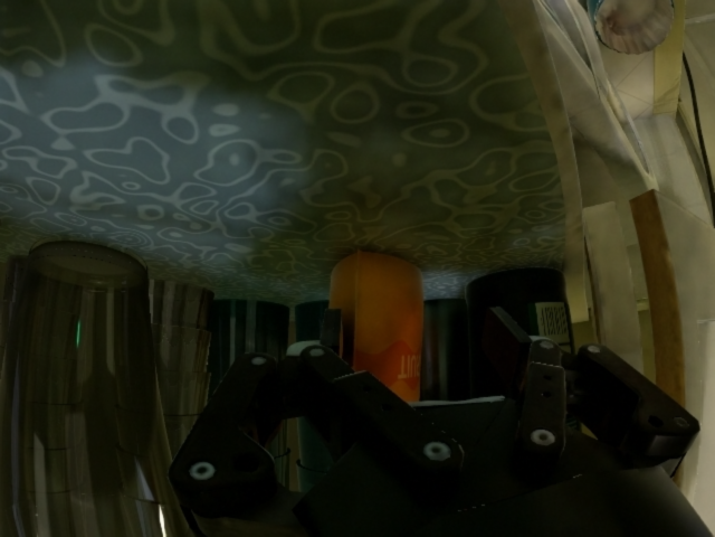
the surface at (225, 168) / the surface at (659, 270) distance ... 20.0 centimetres
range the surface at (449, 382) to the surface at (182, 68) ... 26.5 centimetres
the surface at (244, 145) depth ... 8.7 centimetres
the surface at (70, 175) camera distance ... 8.9 centimetres
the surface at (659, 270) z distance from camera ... 14.6 centimetres
